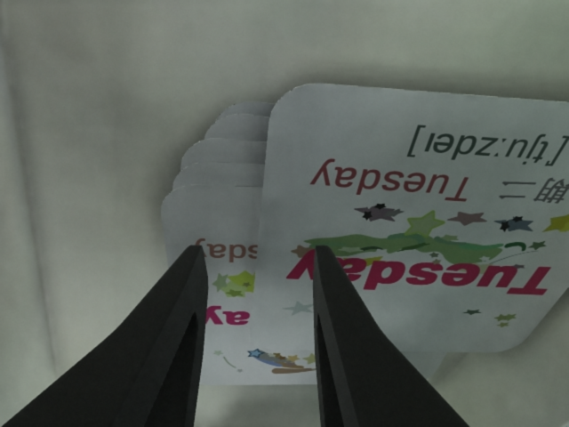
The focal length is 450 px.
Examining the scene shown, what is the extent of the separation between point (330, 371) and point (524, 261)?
7.4 cm

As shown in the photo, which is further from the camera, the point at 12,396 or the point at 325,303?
the point at 12,396

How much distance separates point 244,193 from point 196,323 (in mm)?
34

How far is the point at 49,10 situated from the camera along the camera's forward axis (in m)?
0.09

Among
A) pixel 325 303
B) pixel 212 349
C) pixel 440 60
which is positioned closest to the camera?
pixel 325 303

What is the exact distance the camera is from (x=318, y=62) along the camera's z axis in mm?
101

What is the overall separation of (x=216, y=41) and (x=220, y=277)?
0.218ft

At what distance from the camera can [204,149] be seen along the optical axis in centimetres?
10.7

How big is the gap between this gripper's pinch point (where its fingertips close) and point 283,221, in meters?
0.01

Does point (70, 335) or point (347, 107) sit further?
point (70, 335)

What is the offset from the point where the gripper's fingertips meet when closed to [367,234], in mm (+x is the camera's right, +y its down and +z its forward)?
(28, -6, 13)

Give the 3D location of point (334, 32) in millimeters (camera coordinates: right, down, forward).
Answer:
(11, -39, 96)

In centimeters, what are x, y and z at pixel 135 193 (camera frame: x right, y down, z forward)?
(-4.1, -0.6, 12.3)

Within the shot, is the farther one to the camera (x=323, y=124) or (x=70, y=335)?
(x=70, y=335)

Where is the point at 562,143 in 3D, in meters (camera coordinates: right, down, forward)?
(0.064, -0.016, 0.103)

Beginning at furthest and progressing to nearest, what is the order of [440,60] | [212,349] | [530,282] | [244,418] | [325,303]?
[244,418], [212,349], [530,282], [440,60], [325,303]

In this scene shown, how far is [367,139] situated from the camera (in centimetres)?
10.0

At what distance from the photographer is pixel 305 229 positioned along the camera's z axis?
11.8 cm

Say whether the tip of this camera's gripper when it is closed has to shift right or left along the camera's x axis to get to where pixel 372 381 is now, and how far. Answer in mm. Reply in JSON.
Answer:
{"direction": "right", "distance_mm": 18}

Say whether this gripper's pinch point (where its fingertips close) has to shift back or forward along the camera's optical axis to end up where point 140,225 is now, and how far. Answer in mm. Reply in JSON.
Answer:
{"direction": "forward", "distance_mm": 24}

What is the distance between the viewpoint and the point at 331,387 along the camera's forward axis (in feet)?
0.30

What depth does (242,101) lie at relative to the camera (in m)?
0.11

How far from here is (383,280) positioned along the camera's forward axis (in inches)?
5.25

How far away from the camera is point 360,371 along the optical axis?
2.43 inches

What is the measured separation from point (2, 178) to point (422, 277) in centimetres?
11.6

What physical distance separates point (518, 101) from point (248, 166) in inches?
2.43

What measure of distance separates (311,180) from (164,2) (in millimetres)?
49
